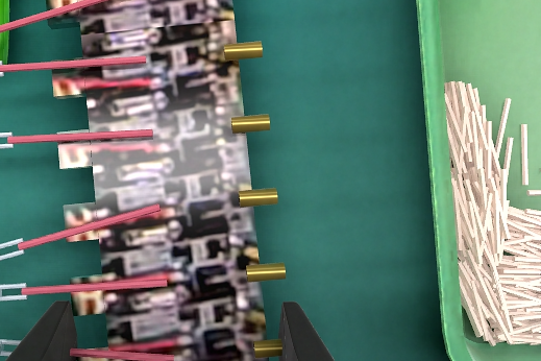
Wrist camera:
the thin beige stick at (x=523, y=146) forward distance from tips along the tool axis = 4 centimetres
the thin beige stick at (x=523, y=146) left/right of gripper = right
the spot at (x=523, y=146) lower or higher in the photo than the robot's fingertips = higher
